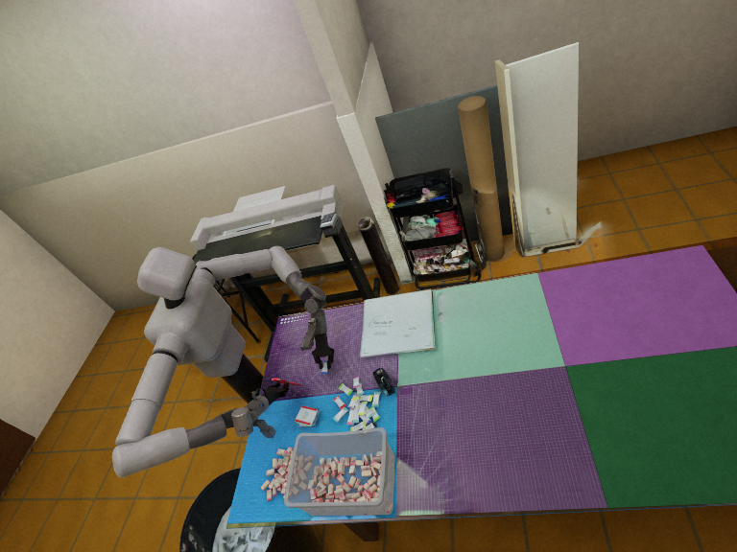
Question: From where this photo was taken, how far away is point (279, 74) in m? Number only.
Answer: 2.38

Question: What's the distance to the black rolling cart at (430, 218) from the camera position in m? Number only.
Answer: 2.85

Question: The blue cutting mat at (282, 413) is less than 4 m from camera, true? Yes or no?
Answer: yes

